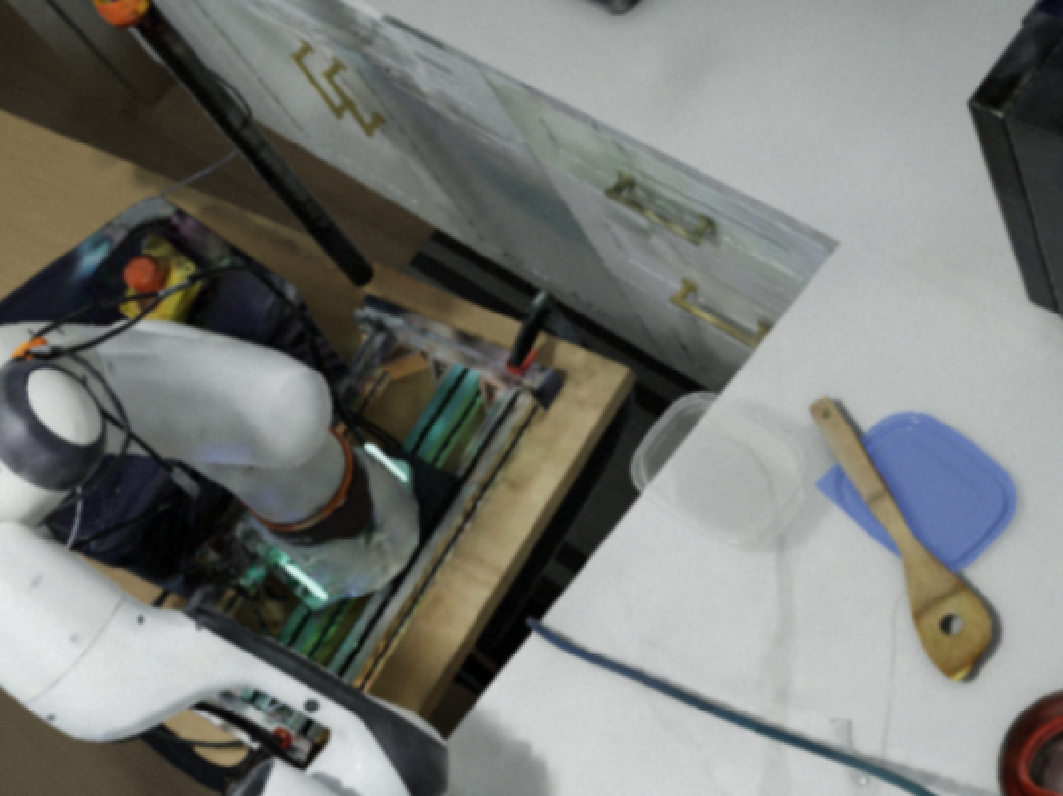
Between the clear plastic container at (706, 458) and the cabinet door at (447, 162), the one that lies farther from the camera is the cabinet door.
The clear plastic container at (706, 458) and the cabinet door at (447, 162) are 1.05 m apart.
The depth of the wooden spatula is 1.53 m.
The clear plastic container at (706, 458) has a width of 0.15 m.
